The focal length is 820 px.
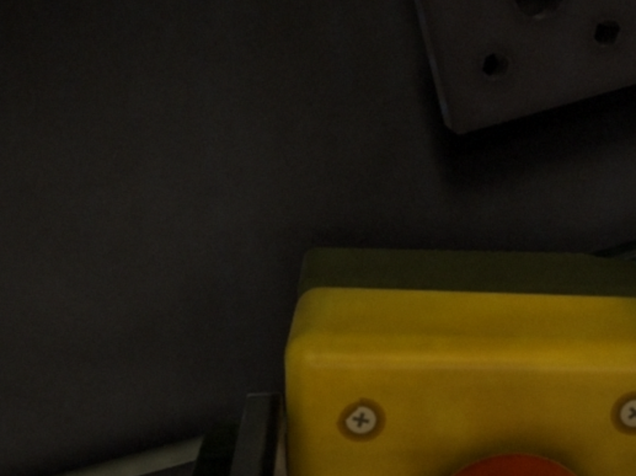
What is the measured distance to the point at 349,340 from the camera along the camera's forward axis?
0.448ft

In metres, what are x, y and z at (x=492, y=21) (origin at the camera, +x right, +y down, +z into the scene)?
(0.038, -0.047, 0.180)

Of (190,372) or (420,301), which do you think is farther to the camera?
(190,372)

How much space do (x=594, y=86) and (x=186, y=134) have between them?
0.310 feet

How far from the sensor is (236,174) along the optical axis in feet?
0.651

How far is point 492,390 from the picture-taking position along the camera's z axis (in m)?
0.136

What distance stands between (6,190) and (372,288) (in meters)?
0.095

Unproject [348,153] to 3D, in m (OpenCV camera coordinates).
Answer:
(0.007, -0.020, 0.198)

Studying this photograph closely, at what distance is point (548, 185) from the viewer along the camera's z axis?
0.658 feet

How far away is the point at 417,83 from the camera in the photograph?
0.635 ft

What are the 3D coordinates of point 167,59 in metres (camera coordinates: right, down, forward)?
(-0.035, -0.041, 0.191)

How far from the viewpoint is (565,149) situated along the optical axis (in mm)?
198

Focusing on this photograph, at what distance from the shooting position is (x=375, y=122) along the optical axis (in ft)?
0.643

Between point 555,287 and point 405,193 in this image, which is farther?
point 405,193

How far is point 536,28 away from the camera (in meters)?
0.181

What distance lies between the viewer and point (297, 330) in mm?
141

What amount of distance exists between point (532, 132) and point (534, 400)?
0.268 feet

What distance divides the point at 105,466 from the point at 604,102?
0.154 m

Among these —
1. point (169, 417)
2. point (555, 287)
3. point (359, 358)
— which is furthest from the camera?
point (169, 417)

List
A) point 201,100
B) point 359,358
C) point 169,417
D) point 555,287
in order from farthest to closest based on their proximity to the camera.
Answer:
point 169,417 → point 201,100 → point 555,287 → point 359,358

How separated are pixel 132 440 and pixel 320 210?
7.9 cm

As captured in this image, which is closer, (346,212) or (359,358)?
(359,358)

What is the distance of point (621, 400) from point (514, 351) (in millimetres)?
20
